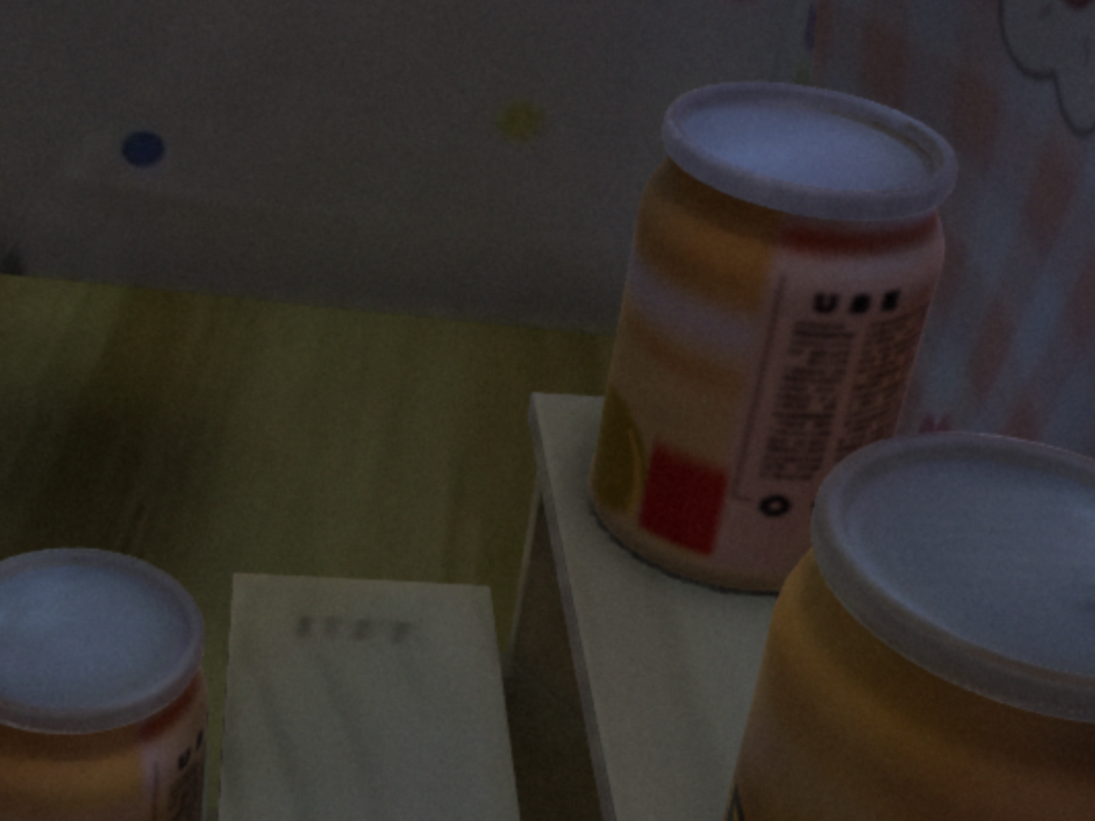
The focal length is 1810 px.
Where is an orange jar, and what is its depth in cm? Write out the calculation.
Location: (716, 341)
Edge pixels: (704, 581), (826, 90)
Apparent size = sqrt((826 - 704)^2 + (581 - 90)^2) = 506 px
Physical size ≈ 11.0 cm
Distance = focal length * physical size / apparent size = 1810 * 11.0 / 506 = 39.3 cm
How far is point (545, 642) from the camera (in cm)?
46.1
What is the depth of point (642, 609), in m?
0.38
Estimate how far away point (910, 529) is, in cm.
25.2
